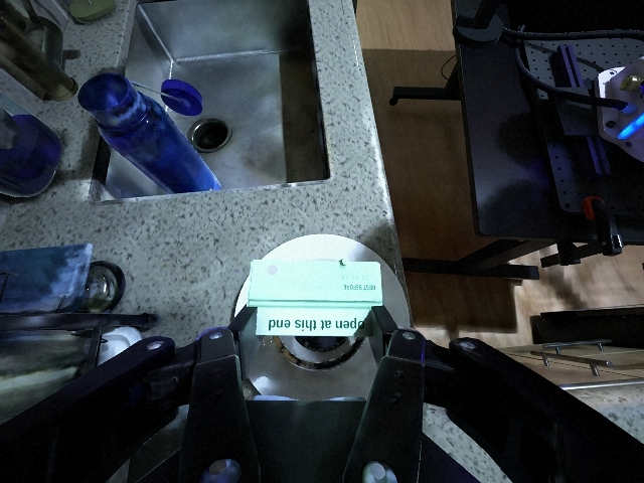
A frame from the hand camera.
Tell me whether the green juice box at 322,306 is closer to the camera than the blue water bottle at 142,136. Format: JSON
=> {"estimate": true}
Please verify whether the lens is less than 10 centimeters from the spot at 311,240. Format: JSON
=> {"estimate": false}
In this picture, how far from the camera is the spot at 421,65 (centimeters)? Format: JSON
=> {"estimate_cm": 164.2}
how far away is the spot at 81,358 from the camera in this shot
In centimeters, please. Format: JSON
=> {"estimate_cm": 26.4}
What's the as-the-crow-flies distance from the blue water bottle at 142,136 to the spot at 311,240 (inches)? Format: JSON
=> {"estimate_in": 10.7}
